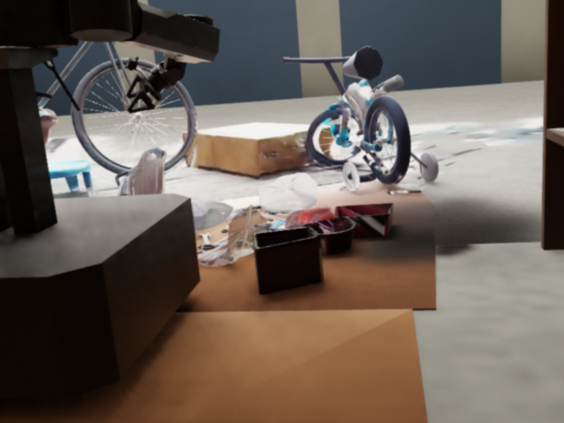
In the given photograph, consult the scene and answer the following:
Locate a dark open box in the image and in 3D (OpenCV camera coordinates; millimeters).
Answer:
(282,270), at (1, 145, 1496)

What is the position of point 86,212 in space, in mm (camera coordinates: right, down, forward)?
(-439, 2, 1369)

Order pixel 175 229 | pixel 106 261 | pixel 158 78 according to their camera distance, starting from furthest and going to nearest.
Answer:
pixel 158 78
pixel 175 229
pixel 106 261

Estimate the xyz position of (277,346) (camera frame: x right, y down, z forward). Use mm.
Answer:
(-9, 268, 1206)

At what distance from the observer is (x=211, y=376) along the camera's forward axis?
1111 mm

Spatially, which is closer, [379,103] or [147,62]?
[379,103]

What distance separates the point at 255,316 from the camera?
136.1 cm

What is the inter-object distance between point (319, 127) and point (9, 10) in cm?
202.9

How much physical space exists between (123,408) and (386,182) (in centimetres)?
173.3

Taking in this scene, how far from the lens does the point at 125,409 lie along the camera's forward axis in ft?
3.359

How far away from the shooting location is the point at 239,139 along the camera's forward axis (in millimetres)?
3122

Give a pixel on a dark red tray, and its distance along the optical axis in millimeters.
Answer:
[374,225], 1880 millimeters

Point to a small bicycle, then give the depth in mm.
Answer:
(362, 103), 2779 mm

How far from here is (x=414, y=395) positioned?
994mm

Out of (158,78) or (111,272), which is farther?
(158,78)

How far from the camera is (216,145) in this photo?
3344mm

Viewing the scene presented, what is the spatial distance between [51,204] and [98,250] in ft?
0.916

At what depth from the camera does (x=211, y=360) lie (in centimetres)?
117.1

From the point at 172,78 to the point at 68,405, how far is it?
1.063 metres

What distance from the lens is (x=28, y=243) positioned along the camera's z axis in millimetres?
1141
